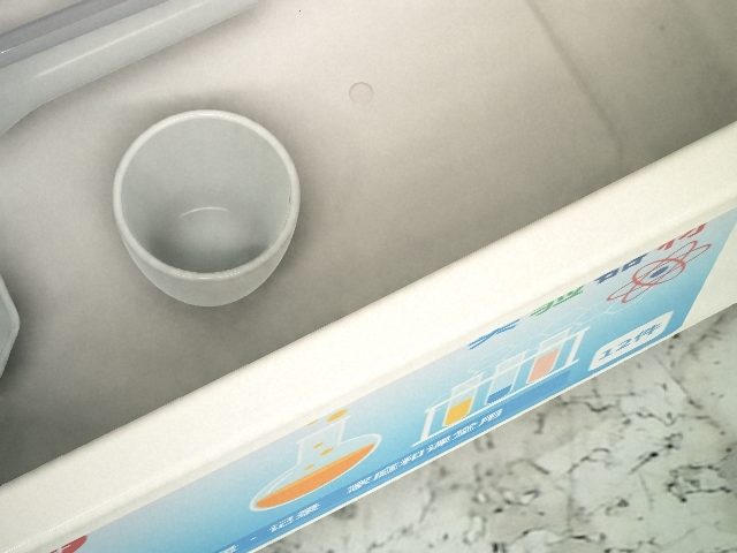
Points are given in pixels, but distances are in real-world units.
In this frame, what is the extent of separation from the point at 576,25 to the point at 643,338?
0.323 feet

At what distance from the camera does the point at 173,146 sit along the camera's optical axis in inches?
27.70

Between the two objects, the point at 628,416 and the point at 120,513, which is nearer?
the point at 120,513

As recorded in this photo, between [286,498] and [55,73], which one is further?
[55,73]

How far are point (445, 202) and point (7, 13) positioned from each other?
4.81 inches

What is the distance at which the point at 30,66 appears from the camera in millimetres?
719

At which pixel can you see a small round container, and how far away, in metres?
(218, 194), 0.722 metres

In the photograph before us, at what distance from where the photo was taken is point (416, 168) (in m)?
0.73

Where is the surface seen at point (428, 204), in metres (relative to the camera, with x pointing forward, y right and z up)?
(0.729, 0.015, 0.018)

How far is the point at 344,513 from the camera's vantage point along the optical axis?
2.308ft

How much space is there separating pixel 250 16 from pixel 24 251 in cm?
8.5

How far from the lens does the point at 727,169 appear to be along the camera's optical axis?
1.803ft

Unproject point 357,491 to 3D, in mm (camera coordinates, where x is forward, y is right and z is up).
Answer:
(683, -3, -50)

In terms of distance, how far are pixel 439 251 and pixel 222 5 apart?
0.08 metres

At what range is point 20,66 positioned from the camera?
71.9 cm

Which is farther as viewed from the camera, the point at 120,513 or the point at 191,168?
the point at 191,168

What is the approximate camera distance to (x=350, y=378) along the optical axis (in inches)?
20.93

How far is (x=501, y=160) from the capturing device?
73.4 cm
